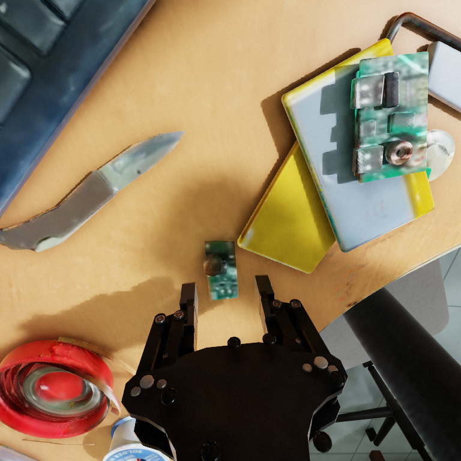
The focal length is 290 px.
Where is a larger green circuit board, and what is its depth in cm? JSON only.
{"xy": [396, 108], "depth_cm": 14.2}
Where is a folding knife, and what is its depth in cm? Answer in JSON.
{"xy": [65, 215], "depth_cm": 17.1}
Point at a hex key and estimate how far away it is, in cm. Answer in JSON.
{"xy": [446, 36], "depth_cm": 15.0}
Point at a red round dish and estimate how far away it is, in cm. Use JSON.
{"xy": [34, 391], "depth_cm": 21.9}
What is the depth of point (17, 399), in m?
0.23
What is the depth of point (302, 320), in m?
0.15
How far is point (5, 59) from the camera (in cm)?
12.3
